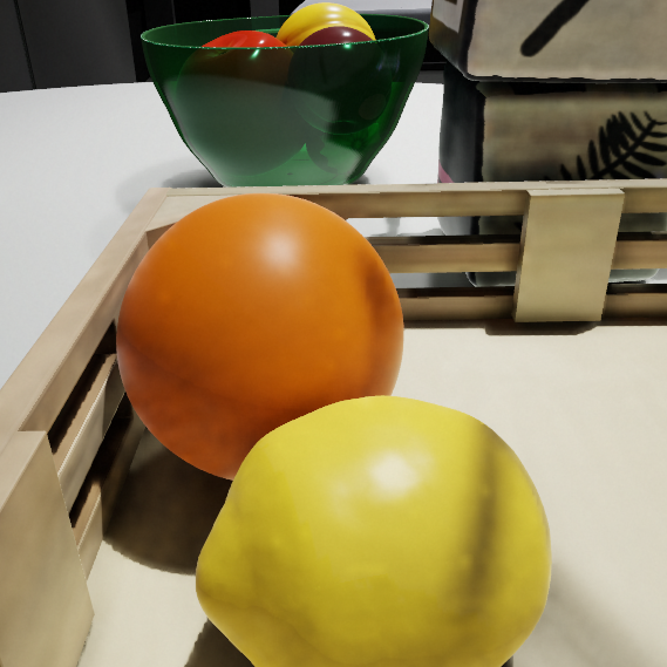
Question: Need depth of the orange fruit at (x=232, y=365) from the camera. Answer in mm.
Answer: 136 mm

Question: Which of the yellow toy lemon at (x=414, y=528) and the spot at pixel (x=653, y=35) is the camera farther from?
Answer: the spot at pixel (x=653, y=35)

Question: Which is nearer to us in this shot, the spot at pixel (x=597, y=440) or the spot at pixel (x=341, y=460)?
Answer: the spot at pixel (x=341, y=460)

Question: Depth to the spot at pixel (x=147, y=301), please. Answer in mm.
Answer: 145 mm

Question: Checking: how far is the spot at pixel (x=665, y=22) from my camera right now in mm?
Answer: 220 mm

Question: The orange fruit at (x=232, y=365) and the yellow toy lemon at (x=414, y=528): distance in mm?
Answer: 52 mm

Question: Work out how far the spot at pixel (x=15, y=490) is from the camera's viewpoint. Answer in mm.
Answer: 106 mm

